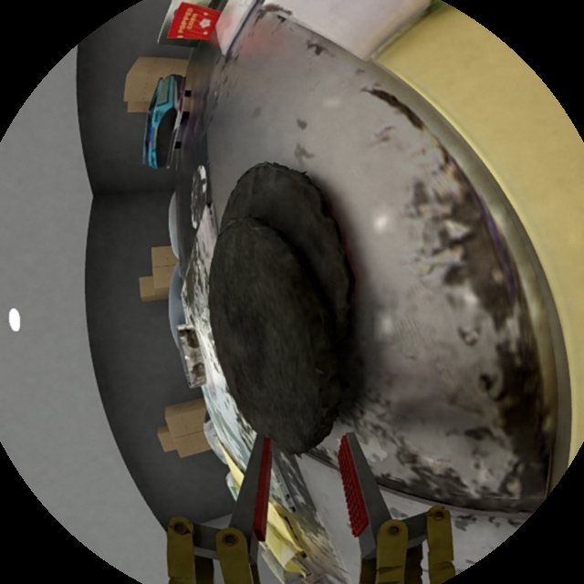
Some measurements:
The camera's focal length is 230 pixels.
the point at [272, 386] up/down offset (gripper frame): up 2cm
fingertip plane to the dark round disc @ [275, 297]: 3cm
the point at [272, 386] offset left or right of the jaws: left 2cm
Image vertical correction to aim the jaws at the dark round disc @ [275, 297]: up
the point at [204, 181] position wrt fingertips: left 17cm, up 24cm, forward 31cm
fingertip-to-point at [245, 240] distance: 14cm
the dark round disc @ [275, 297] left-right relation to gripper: left
